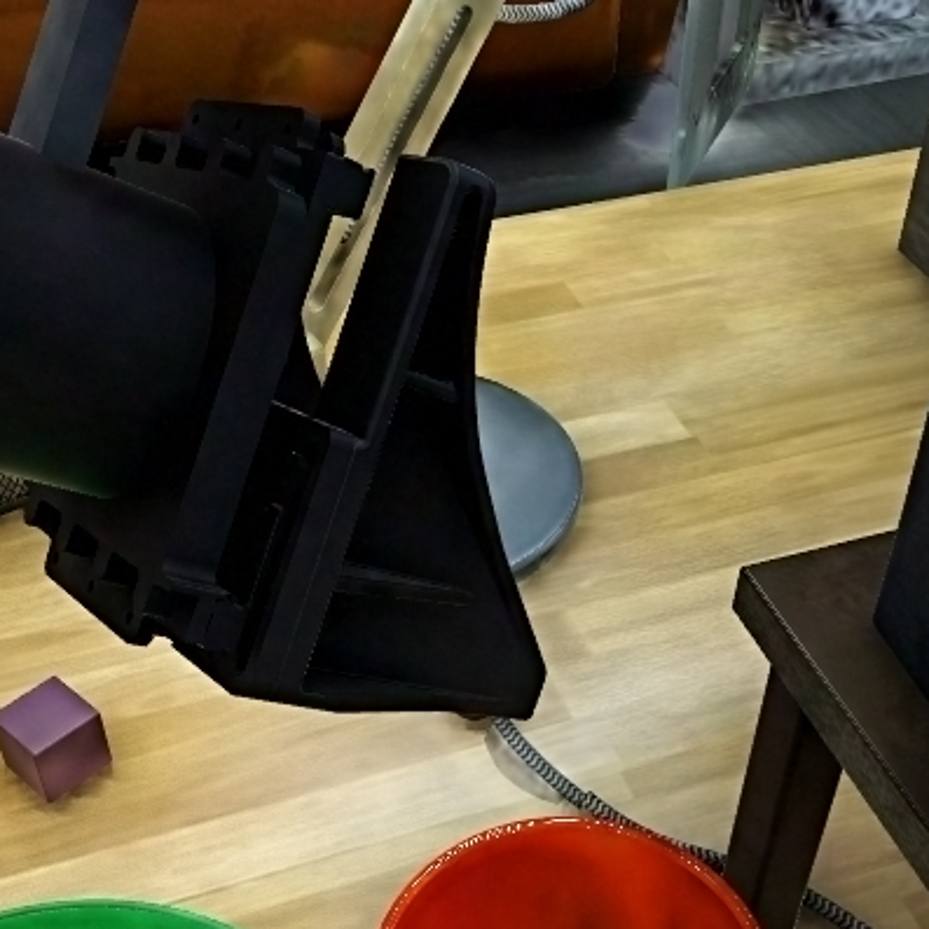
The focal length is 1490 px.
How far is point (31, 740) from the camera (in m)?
0.483
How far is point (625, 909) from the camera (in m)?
0.441
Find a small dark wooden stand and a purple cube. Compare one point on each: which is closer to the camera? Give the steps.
Small dark wooden stand: at (864, 733), depth ≈ 33.6 cm
Purple cube: at (45, 728), depth ≈ 48.7 cm
Depths: 33.6 < 48.7
Closer: small dark wooden stand
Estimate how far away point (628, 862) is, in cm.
43.4
